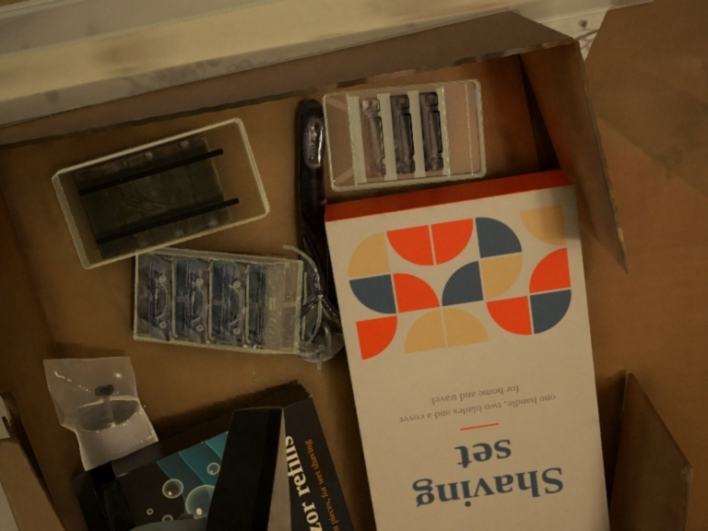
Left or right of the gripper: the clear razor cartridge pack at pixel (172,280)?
My answer: left.
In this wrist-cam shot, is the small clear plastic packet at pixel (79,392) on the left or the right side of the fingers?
The small clear plastic packet at pixel (79,392)? left.
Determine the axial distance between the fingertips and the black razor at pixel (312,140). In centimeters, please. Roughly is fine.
34 centimeters forward.
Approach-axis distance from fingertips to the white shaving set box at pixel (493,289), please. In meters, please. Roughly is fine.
That'd be 0.30 meters.
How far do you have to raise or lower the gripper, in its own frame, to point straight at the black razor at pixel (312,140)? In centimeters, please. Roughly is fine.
For the arm to point straight at the black razor at pixel (312,140), its up/down shift in the end effector's frame is 2 centimeters down.
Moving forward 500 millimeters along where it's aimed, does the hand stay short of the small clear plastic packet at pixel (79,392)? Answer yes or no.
No
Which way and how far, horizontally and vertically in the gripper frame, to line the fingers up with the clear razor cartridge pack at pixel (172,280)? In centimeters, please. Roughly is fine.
Move the gripper 11 centimeters left and 8 centimeters down.
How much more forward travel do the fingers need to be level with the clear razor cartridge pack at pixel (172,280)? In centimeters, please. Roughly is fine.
I'd say 32 centimeters.
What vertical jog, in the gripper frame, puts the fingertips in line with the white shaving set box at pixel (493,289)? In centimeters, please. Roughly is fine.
The gripper should go 8 centimeters down.
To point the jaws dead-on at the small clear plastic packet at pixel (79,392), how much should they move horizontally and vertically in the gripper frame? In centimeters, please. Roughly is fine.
Move 16 centimeters left and 13 centimeters down.
